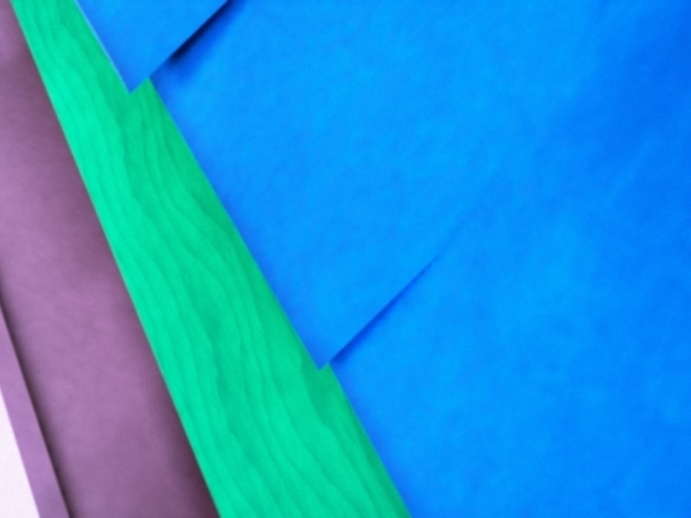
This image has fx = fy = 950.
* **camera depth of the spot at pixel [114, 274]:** 33.0 cm.
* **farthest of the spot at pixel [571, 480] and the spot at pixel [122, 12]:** The spot at pixel [122, 12].
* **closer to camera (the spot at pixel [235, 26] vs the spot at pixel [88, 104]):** The spot at pixel [235, 26].
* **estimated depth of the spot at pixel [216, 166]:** 17.6 cm.
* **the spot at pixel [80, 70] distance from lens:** 24.2 cm.
